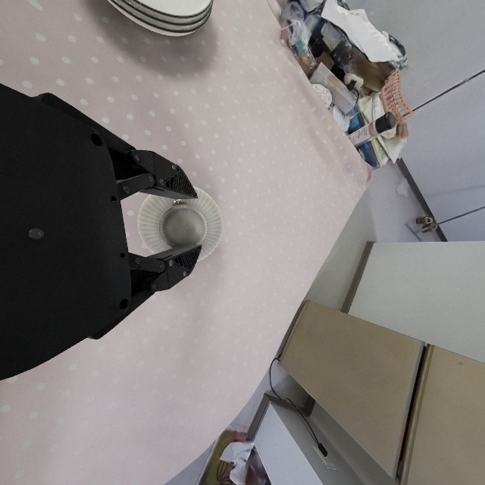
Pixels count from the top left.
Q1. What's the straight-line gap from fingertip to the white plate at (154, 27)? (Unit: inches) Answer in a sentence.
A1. From the end effector fingertips to the white plate at (154, 27) it is 12.7 inches.

